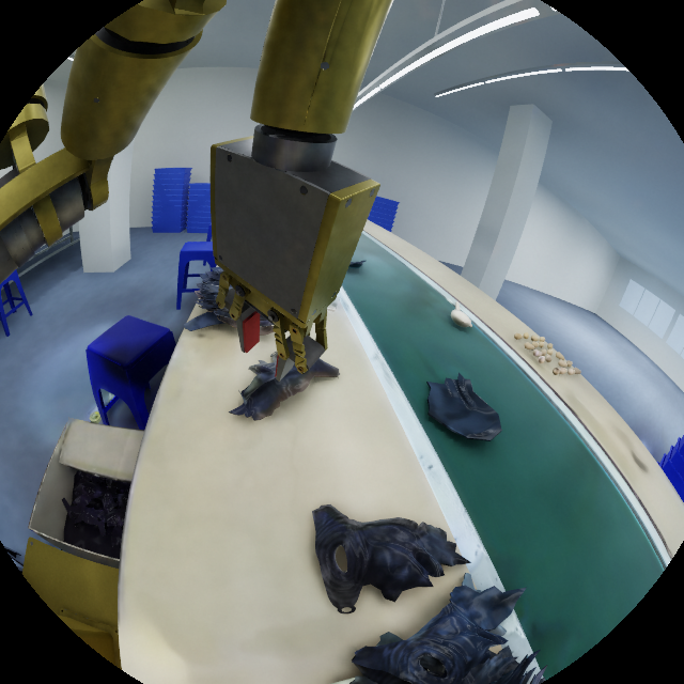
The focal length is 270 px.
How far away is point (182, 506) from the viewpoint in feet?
0.648

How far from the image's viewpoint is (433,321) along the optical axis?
2.303ft

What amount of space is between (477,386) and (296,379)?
353 mm

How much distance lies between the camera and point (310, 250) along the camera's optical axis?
0.420 feet

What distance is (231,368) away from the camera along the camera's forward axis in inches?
15.00

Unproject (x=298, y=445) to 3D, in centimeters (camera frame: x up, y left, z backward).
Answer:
(-12.0, 5.0, -29.9)

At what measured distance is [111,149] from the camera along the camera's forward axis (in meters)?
0.103

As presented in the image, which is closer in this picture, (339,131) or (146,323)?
(339,131)

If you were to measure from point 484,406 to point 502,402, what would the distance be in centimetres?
10.0

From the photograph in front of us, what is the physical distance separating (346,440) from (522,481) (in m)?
0.270

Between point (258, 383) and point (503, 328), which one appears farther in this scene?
point (503, 328)

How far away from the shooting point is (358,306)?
672 mm

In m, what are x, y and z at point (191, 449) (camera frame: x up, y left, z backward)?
(-0.119, 0.166, -0.254)

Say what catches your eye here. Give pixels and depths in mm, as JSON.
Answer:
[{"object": "dark jagged sheet", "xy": [446, 405], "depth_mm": 412}, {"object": "crumpled dark sheet", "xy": [397, 564], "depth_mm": 173}, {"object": "blue stool", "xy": [136, 364], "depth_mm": 695}]

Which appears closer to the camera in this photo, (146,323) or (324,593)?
(324,593)

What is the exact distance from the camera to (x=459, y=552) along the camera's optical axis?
209mm

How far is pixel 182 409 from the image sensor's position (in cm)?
29.4

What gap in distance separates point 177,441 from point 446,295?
91.2 centimetres
